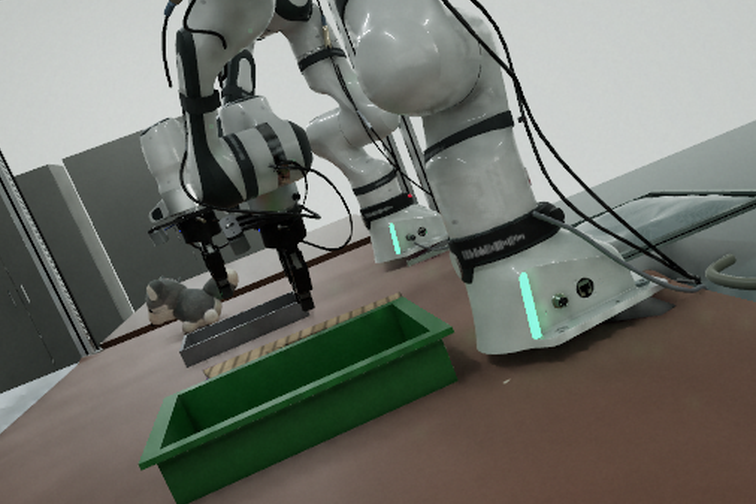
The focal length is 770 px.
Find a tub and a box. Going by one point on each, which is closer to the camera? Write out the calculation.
Tub: pixel (298, 377), depth ~ 112.3 cm
Box: pixel (218, 344), depth ~ 165.9 cm
Compare the depths: 112.3 < 165.9
Closer to the camera: tub
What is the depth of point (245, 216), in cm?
129.6
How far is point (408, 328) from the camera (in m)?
1.082
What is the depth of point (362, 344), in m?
1.141
